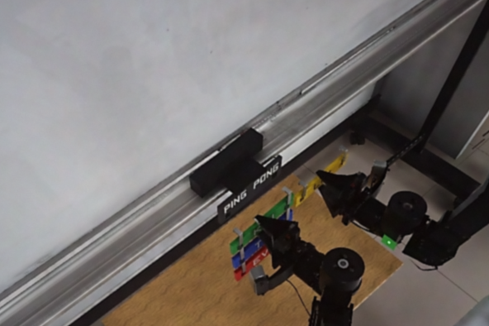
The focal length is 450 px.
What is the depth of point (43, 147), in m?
0.576
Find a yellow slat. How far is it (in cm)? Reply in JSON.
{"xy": [308, 189], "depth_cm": 93.4}
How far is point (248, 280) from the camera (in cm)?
110.0
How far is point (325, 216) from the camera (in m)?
1.170
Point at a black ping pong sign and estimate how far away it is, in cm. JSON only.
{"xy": [229, 170], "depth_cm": 83.6}
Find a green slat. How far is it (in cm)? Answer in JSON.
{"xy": [253, 228], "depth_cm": 83.5}
